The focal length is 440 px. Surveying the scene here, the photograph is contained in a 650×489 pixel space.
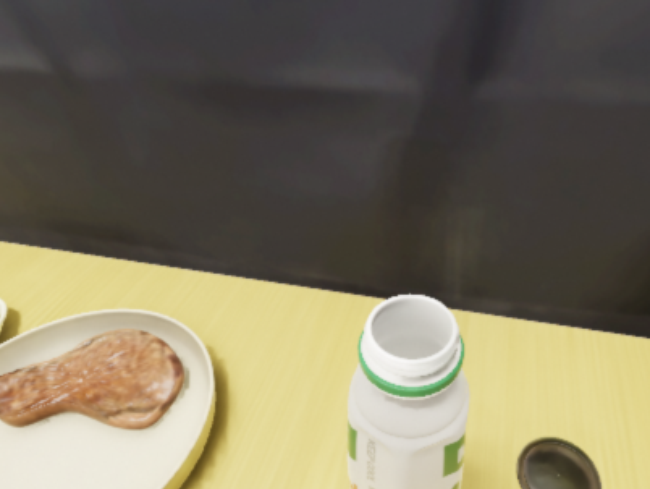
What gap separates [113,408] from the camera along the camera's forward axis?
0.363m

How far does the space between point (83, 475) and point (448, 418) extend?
0.294 meters

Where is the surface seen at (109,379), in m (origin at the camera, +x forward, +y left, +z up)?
(0.382, 0.164, -0.113)

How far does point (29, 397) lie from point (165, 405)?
0.102 meters

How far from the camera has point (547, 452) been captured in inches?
11.37

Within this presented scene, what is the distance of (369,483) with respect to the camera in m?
0.195

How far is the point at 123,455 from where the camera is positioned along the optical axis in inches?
13.49

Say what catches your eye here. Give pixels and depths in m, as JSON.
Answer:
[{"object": "white green drink bottle", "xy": [406, 436], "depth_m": 0.161}]

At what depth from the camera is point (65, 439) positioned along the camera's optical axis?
1.185 feet

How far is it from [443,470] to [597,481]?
7.10 inches

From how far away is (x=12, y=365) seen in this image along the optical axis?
413 mm

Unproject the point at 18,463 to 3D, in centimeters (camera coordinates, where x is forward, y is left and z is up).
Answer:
(35.1, 21.3, -16.4)

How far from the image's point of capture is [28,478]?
340 mm

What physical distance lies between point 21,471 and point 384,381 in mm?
323

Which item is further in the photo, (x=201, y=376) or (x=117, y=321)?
(x=117, y=321)

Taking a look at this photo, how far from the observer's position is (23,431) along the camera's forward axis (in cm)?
37.3

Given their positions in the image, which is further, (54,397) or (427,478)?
(54,397)
